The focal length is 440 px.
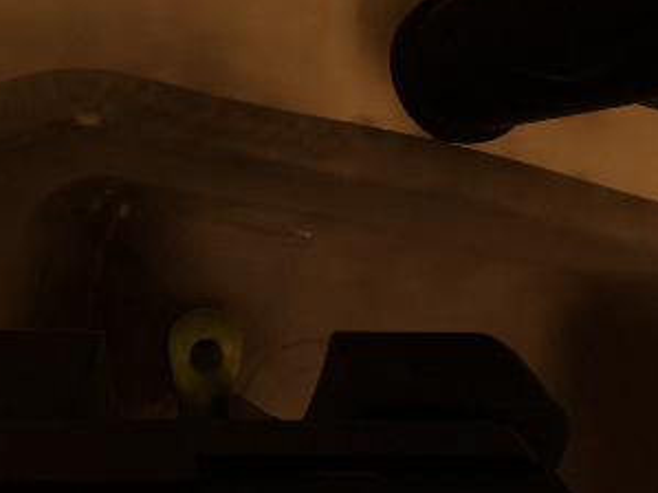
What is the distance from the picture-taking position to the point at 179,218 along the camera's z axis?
0.470ft

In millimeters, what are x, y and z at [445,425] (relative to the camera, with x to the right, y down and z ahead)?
(8, 14, 46)

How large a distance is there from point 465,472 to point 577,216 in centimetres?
9.4

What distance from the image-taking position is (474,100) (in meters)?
0.094

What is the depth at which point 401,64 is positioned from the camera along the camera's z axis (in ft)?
0.330

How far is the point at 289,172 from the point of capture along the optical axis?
0.093 meters

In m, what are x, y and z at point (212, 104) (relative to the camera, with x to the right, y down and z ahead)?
(-0.024, -0.029, 0.081)

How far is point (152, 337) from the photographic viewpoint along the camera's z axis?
14.8cm

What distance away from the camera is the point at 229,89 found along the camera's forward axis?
3.44 inches

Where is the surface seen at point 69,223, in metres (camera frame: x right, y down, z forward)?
(-0.084, -0.008, 0.127)

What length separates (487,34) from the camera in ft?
0.271

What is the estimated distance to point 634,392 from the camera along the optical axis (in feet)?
0.658

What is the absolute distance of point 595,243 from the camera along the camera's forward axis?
0.451 ft

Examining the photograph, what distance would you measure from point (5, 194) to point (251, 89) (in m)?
0.060

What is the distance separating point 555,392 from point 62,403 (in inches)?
8.20
